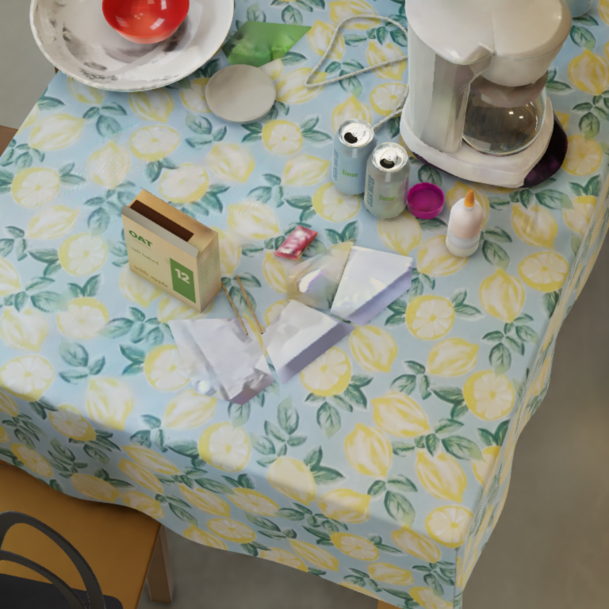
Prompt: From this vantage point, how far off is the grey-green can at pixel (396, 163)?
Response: 2.40m

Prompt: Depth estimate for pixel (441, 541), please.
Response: 2.23m

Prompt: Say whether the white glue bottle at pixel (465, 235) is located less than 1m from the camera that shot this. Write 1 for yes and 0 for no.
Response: 0

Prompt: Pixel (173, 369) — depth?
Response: 2.36m

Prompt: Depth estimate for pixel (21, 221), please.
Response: 2.48m

